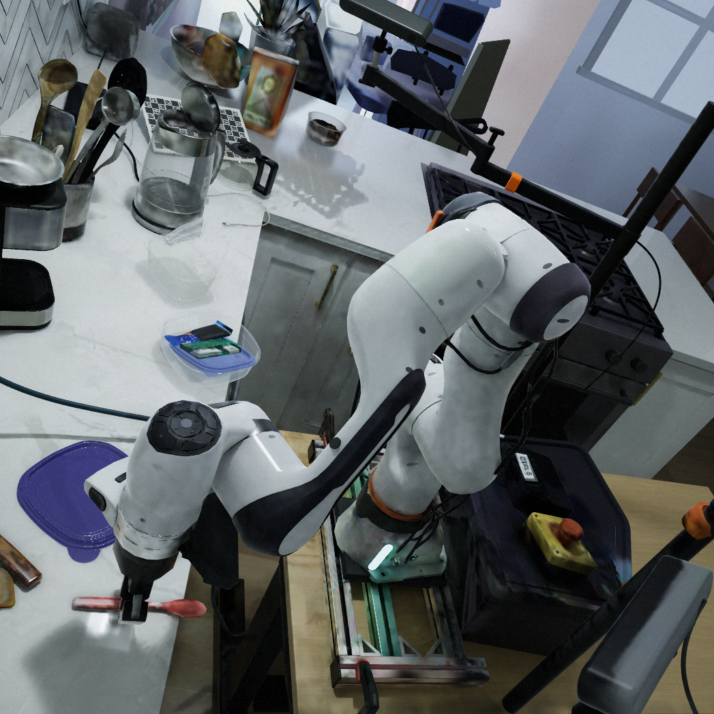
Prompt: How far is the glass kettle at (160, 197) away from the point at (15, 293) in feet? Leave out the unit.
Response: 1.4

Prompt: Tell me how far into the scene the point at (414, 452) sits, measured from the camera. Measure in feet. Leave out the unit.
Response: 3.7

Prompt: Which of the point at (19, 145) and the glass kettle at (160, 197) is the camera farther from?
Response: glass kettle at (160, 197)

